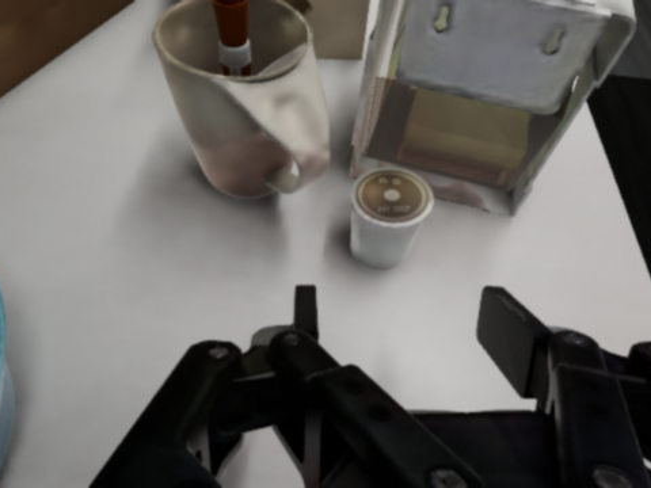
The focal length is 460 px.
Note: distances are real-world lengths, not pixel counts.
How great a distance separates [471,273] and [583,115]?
0.652ft

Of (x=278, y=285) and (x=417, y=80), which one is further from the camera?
(x=278, y=285)

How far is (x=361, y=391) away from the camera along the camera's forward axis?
0.300 ft

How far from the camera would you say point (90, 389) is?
0.752 feet

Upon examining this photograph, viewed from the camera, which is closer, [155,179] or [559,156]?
[155,179]

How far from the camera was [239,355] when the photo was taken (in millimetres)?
112

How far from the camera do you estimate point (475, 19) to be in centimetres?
21.5

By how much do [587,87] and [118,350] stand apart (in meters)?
0.28

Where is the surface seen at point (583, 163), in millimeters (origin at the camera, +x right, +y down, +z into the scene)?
(194, -60, 349)

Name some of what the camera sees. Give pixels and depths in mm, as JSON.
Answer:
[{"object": "small white cup", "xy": [380, 229], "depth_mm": 247}]

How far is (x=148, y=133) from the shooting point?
339mm

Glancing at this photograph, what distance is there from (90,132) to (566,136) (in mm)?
365

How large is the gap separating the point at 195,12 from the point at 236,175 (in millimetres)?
94

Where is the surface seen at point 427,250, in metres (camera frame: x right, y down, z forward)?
(0.065, 0.004, 0.293)

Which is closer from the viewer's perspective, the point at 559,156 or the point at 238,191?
the point at 238,191

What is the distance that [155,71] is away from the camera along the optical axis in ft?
1.25

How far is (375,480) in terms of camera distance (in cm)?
7.9

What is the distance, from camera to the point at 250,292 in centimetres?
26.7
